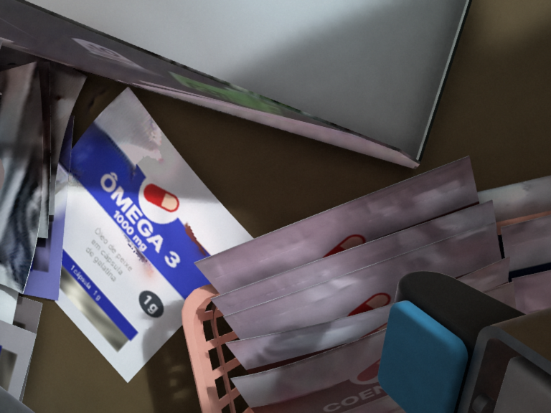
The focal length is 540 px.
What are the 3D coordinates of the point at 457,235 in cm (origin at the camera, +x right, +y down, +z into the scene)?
(5.2, 0.8, 15.7)

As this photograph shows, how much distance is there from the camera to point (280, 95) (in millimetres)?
228

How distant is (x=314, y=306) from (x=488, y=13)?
5.35 inches

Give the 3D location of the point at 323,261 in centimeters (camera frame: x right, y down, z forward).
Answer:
(1.4, 1.6, 16.2)

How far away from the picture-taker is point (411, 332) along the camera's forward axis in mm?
105

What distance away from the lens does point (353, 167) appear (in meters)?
0.22

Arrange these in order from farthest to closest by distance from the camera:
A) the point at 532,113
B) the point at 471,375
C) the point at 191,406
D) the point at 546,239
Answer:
the point at 191,406 → the point at 532,113 → the point at 546,239 → the point at 471,375

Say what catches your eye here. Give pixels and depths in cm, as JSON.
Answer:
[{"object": "pink plastic basket", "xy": [200, 300], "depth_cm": 18.3}]

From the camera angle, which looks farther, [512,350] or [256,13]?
[256,13]

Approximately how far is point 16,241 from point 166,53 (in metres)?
0.11

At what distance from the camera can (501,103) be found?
213 millimetres

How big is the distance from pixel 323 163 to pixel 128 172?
0.09 m

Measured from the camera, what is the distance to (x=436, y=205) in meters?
0.16

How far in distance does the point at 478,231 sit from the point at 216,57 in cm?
13.4

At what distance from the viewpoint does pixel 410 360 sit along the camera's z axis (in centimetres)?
10.6

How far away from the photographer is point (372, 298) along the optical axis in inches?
6.75

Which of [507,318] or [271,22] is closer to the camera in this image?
[507,318]

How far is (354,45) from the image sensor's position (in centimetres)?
22.2
